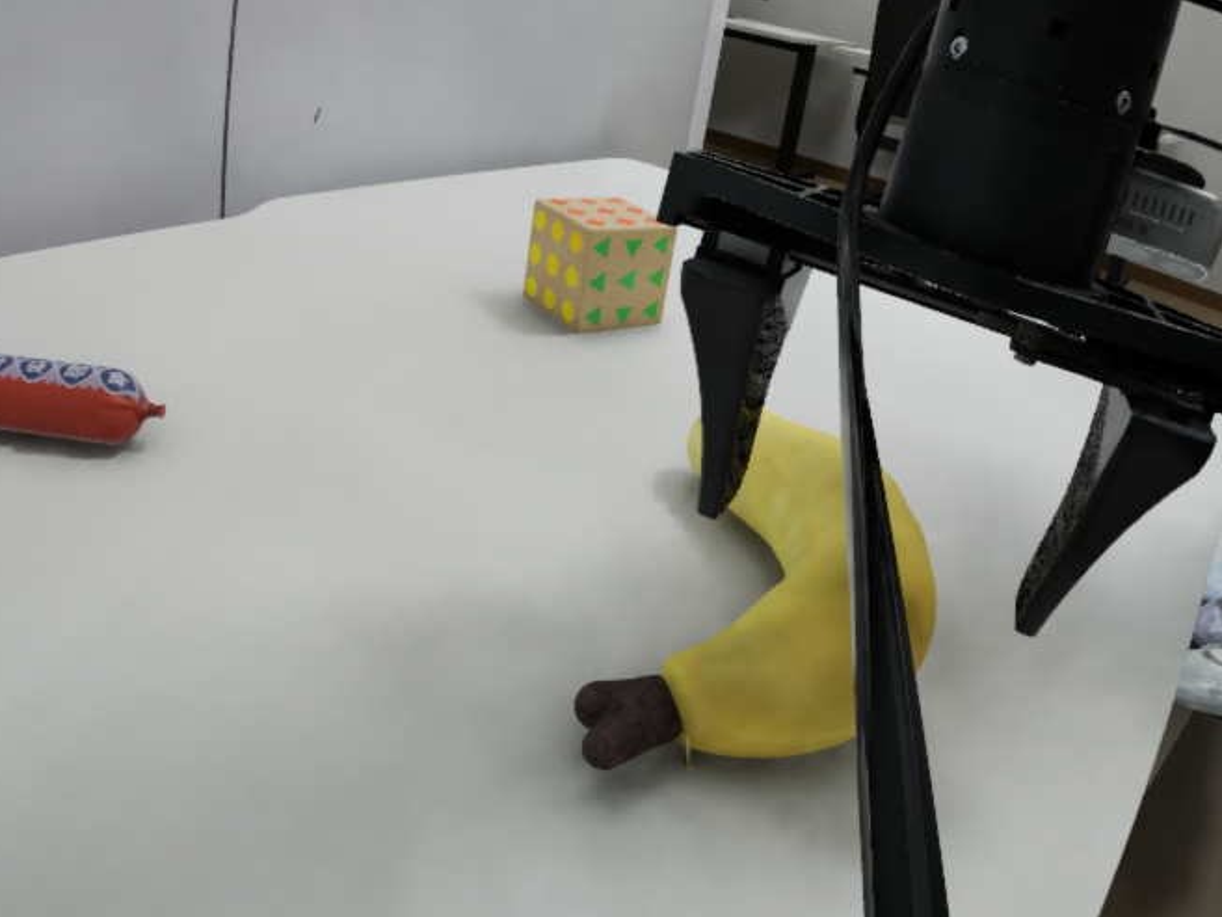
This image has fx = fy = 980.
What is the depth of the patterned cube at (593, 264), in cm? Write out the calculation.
Physical size ≈ 7.7 cm
Edge pixels: (528, 257), (669, 274)
Apparent size = √((669 - 528)² + (274 - 257)²) = 142 px
Distance = focal length · physical size / apparent size = 980 · 7.7 / 142 = 53.1 cm
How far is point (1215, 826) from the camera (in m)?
1.158
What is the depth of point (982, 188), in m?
0.209
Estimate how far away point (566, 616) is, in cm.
28.7
